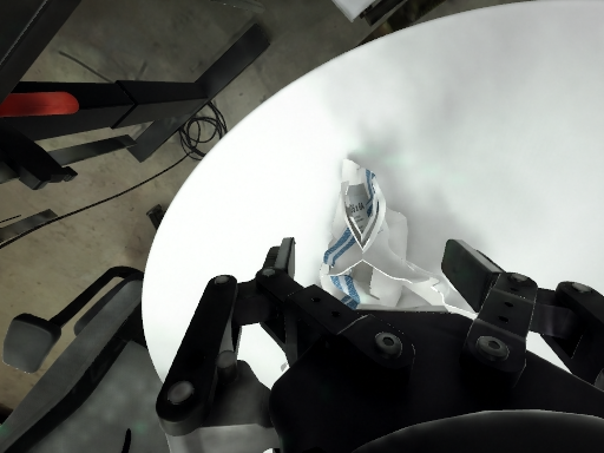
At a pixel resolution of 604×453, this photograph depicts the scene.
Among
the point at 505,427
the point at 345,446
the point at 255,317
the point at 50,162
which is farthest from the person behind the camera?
the point at 50,162

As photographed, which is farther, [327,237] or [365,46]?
[327,237]

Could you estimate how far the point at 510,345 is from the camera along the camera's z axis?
0.222ft

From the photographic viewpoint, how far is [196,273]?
13.71 inches

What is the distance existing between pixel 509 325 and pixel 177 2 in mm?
1073

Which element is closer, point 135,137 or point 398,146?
point 398,146

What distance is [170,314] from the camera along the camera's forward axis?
1.264ft

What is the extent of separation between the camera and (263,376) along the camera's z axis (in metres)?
0.437

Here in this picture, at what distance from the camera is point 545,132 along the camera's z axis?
248 millimetres

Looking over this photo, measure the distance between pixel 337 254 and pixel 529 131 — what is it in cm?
21.1

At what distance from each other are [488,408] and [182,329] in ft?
1.367

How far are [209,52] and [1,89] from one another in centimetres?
82.0

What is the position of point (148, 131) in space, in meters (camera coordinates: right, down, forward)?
(-0.513, -0.317, 0.902)

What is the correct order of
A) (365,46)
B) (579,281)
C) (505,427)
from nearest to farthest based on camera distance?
(505,427) → (365,46) → (579,281)

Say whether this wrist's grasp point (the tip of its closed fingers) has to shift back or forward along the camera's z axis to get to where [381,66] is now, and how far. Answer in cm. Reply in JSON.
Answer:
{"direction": "forward", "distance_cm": 6.4}

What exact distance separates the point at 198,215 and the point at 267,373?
283mm

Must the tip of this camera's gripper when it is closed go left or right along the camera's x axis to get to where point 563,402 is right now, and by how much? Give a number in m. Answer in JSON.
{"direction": "right", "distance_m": 0.022}

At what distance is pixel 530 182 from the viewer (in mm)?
269

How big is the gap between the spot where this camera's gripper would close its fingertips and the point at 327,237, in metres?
0.145

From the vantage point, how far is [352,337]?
0.070 m

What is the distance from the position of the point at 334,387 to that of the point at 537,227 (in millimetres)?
334

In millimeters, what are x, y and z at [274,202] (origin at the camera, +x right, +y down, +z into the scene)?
(-30, -26, 296)

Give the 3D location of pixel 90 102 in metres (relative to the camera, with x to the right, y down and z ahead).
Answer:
(-0.330, -0.194, 0.422)

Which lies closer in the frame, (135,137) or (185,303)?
(185,303)

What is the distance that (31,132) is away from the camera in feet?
1.208

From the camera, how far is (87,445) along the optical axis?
18.98 inches

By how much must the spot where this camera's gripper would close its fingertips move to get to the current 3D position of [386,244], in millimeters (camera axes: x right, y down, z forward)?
(32, 5, 58)
